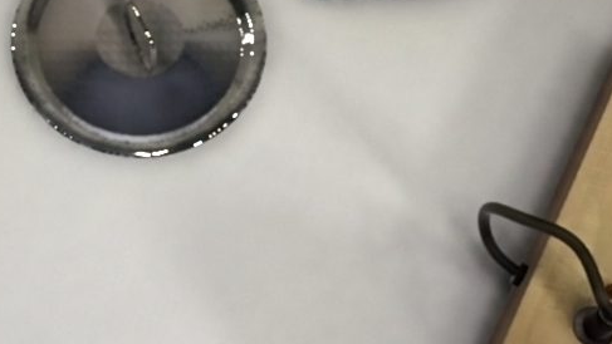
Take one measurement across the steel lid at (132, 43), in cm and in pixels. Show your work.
True size: about 10.0 cm
Endpoints: (11, 43), (267, 43)
Apparent size = 267 - 11 = 256 px
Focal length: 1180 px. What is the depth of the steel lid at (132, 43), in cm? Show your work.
Distance from the camera = focal length * true size / apparent size = 1180 * 10.0 / 256 = 46.1 cm
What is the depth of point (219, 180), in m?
0.448
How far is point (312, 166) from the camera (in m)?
0.452
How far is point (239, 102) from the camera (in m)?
0.455
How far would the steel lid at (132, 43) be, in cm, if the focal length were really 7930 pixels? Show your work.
Distance from the camera = focal length * true size / apparent size = 7930 * 10.0 / 256 = 309.8 cm
